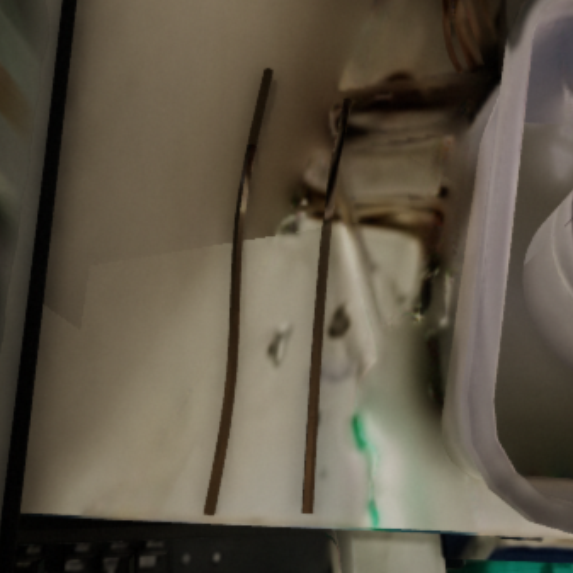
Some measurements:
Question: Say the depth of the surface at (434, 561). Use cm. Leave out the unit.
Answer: 27

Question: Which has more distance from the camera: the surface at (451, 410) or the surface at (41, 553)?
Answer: surface at (41, 553)

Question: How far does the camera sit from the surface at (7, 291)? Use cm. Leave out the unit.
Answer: 20

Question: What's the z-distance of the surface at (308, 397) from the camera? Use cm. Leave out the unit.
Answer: 20

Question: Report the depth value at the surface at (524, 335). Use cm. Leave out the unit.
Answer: 21

